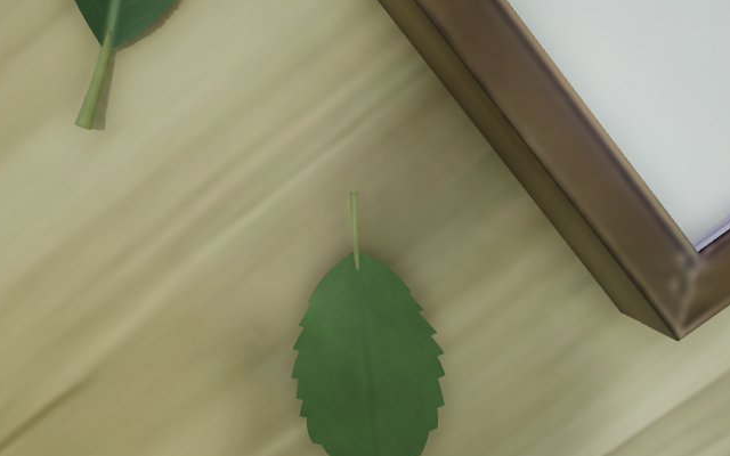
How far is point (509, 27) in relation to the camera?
103 mm

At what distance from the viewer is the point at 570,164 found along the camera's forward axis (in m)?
0.11

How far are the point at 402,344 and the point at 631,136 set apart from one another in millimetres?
77

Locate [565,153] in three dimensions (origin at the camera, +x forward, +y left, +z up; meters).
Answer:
(0.106, -0.044, 0.016)

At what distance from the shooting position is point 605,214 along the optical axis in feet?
0.35

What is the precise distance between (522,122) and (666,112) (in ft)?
0.11

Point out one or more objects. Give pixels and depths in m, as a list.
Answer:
- green leaf (351, 343): 0.131 m

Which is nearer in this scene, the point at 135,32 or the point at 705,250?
the point at 705,250

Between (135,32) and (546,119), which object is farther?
(135,32)

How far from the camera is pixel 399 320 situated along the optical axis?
0.434ft

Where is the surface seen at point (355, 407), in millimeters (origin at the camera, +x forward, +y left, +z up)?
(133, 3, -51)

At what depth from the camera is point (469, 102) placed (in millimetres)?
121

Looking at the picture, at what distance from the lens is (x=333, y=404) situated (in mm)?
134

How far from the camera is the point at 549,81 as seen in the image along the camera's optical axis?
104 mm

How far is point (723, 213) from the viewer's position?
112 mm

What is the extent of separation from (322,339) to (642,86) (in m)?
0.10

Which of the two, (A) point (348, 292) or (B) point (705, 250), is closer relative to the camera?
(B) point (705, 250)

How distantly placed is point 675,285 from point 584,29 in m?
0.06
